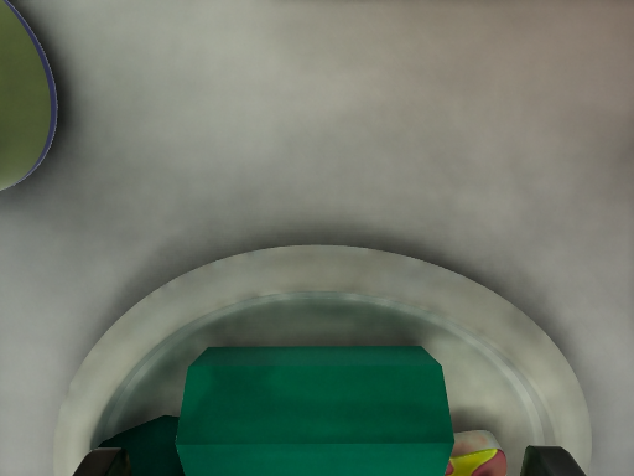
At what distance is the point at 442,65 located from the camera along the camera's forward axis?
0.09 m

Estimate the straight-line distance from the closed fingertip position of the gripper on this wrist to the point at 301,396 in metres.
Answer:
0.01

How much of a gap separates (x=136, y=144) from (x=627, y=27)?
118 millimetres

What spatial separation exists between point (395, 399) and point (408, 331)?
24mm

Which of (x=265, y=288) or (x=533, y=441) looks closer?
(x=265, y=288)

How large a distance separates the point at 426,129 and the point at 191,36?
0.193 feet

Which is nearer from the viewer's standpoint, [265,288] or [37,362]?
[265,288]

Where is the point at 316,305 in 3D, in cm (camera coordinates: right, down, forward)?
(0.0, 1.8, 10.0)

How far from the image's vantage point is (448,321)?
89 mm

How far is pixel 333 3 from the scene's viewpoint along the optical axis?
8.2cm

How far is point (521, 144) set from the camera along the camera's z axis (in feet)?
0.30

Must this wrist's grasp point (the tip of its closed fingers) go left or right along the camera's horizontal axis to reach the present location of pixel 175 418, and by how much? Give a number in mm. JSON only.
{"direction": "left", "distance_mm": 44}

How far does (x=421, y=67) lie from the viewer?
86 mm

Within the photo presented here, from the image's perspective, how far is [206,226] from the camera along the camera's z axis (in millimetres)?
98

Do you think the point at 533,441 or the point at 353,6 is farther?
the point at 533,441

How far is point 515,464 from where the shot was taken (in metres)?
0.12

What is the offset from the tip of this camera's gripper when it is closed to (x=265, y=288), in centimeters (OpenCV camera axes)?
(-1.4, -3.4, 0.3)

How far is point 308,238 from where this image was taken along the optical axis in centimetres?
10.0

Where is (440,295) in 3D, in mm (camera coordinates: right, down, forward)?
(29, 13, 86)

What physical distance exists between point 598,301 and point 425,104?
0.250 ft

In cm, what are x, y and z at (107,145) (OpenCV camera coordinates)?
(-5.2, -2.3, 9.2)

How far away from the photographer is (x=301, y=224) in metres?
0.10

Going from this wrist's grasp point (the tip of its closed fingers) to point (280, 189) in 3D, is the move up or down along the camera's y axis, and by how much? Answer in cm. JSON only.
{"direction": "up", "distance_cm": 5.8}

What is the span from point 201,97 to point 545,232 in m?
0.10

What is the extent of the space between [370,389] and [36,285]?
9.5cm
